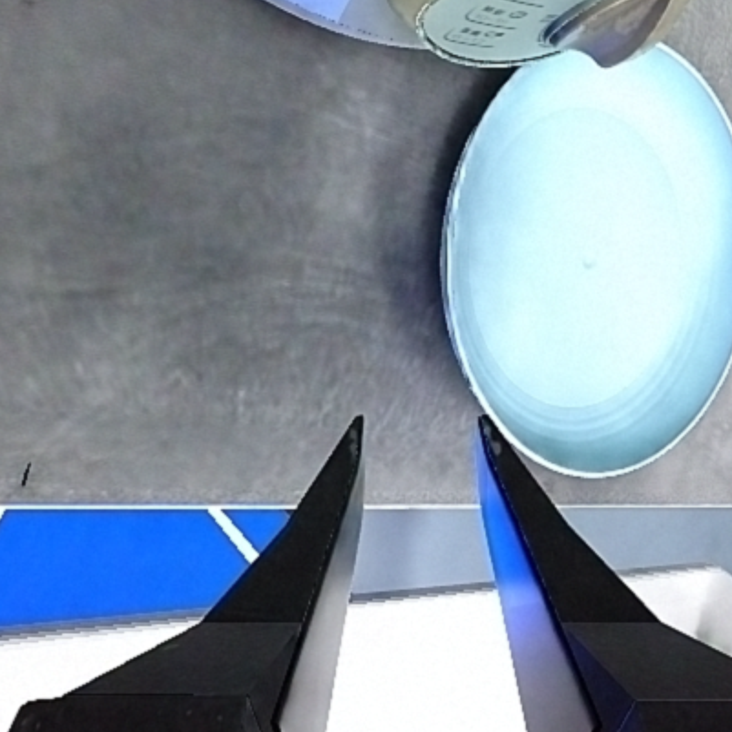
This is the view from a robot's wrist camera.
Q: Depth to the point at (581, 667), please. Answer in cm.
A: The camera is 8.3cm from the point at (581, 667).
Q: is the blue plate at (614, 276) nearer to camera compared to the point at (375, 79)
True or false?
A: False
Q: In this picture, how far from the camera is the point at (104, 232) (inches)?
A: 7.1in.
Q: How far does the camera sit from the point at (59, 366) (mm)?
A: The camera is 182mm from the point at (59, 366).
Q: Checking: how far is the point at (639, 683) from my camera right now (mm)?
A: It's roughly 71mm from the lens.
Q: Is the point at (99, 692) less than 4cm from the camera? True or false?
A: False
